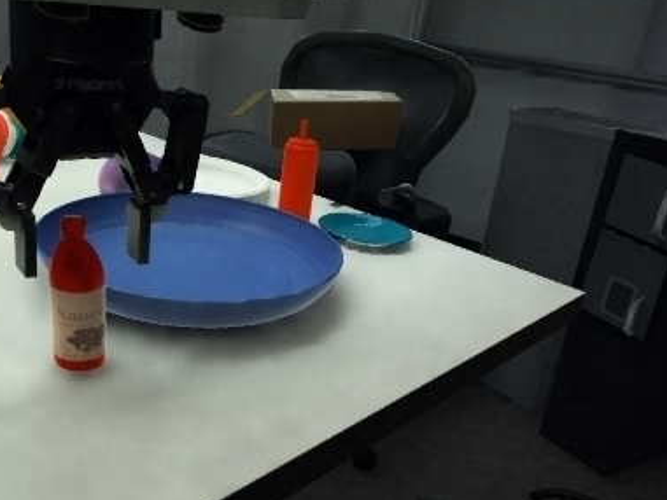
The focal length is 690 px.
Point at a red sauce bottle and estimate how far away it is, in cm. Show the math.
Location: (83, 320)
Opposite edges: (75, 215), (79, 372)
Apparent size = √((79 − 75)² + (372 − 215)²) = 157 px
Physical size ≈ 9.8 cm
Distance from the camera = focal length × physical size / apparent size = 690 × 9.8 / 157 = 43.1 cm
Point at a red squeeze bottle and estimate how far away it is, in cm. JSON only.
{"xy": [298, 189], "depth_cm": 69.7}
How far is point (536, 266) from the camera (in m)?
1.821
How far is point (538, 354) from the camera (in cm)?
187.1
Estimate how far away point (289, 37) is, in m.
2.027
